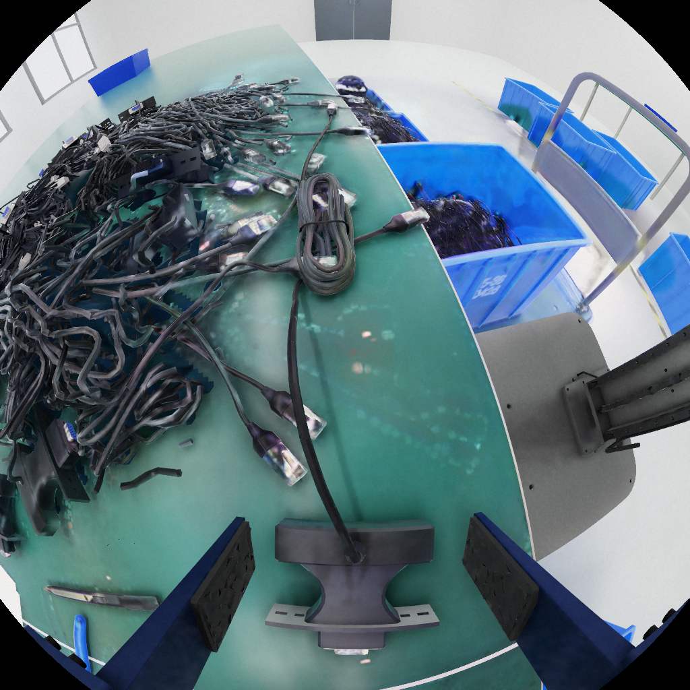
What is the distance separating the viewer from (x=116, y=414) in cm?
12.9

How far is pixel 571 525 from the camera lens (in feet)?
1.358

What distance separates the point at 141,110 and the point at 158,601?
75.1 cm

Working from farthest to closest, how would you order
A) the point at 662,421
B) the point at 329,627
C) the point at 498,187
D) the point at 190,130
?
the point at 498,187, the point at 662,421, the point at 190,130, the point at 329,627

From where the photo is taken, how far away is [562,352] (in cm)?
57.1

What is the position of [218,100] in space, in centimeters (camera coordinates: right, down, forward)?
(-19.5, -37.6, 31.5)

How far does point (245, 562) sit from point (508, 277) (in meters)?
0.702

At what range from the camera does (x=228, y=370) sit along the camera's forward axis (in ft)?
0.522

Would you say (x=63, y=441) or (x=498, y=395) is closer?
(x=63, y=441)

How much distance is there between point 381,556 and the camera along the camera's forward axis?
110 mm

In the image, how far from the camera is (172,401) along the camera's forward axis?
158mm

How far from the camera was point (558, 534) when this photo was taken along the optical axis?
411 mm

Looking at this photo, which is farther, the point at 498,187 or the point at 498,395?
the point at 498,187

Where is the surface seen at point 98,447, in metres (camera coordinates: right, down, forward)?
(-0.142, 0.059, 0.121)

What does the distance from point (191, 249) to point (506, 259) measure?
562 millimetres

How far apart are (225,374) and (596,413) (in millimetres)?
686

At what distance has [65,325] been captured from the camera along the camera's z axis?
12.2 cm
